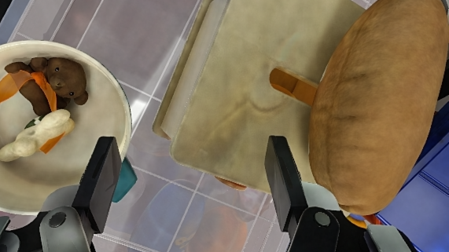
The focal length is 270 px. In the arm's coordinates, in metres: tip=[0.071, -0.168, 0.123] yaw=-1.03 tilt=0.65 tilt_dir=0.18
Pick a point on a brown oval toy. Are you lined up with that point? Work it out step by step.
Brown oval toy: pixel (379, 94)
Where the gripper would land if lowered vertically: (182, 128)
Gap right in the image ≈ 0.091 m
Gap up in the image ≈ 0.021 m
Image right, in the arm's axes = (cos(yaw), sin(yaw)) = (cos(-1.03), sin(-1.03)) = (0.515, -0.857)
Image up, in the arm's axes = (-sin(yaw), cos(yaw)) = (0.857, 0.515)
Move = gap right * image right + gap up * image up = 0.091 * (0.515, -0.857) + 0.021 * (0.857, 0.515) = (0.065, -0.067) m
New position = tip + move = (0.071, -0.168) + (0.065, -0.067) = (0.136, -0.235) m
Length of the move = sqrt(0.065^2 + (-0.067)^2) = 0.093 m
Lined up (within 0.02 m)? 0.093 >= 0.02, so no
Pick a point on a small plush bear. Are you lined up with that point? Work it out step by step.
Small plush bear: pixel (48, 82)
Where the gripper would land if lowered vertically: (182, 128)
Gap right in the image ≈ -0.096 m
Gap up in the image ≈ 0.029 m
Image right, in the arm's axes = (cos(yaw), sin(yaw)) = (cos(-1.03), sin(-1.03)) = (0.515, -0.857)
Image up, in the arm's axes = (-sin(yaw), cos(yaw)) = (0.857, 0.515)
Move = gap right * image right + gap up * image up = -0.096 * (0.515, -0.857) + 0.029 * (0.857, 0.515) = (-0.025, 0.097) m
New position = tip + move = (0.071, -0.168) + (-0.025, 0.097) = (0.046, -0.071) m
Length of the move = sqrt((-0.025)^2 + 0.097^2) = 0.100 m
Lined up (within 0.02 m)? 0.100 >= 0.02, so no
